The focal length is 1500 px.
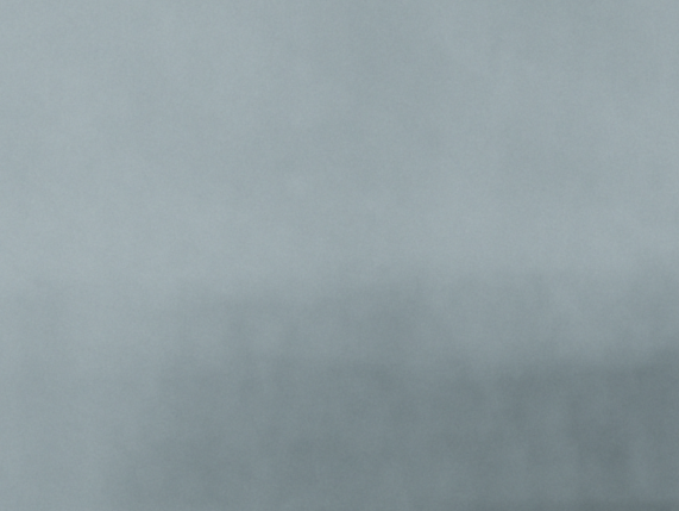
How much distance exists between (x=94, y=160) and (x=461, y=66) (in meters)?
0.033

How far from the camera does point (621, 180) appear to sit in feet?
0.423

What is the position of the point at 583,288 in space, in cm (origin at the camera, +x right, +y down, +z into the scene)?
(2.2, 0.3, 13.3)

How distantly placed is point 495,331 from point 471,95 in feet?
0.073

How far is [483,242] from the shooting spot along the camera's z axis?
0.132m

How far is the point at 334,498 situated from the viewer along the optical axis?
5.63 inches

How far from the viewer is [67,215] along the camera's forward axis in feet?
0.439

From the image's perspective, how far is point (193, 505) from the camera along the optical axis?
144 mm

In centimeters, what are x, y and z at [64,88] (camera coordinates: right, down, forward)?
(-2.3, -1.4, 12.9)

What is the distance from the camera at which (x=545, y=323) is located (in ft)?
0.442

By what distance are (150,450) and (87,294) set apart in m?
0.016

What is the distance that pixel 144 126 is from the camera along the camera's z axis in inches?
5.13

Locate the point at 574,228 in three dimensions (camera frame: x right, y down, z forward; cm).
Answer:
(2.1, -0.2, 13.1)

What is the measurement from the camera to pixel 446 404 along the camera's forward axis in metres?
0.138

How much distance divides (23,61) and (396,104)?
0.031 meters

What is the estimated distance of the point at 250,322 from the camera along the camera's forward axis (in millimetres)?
137
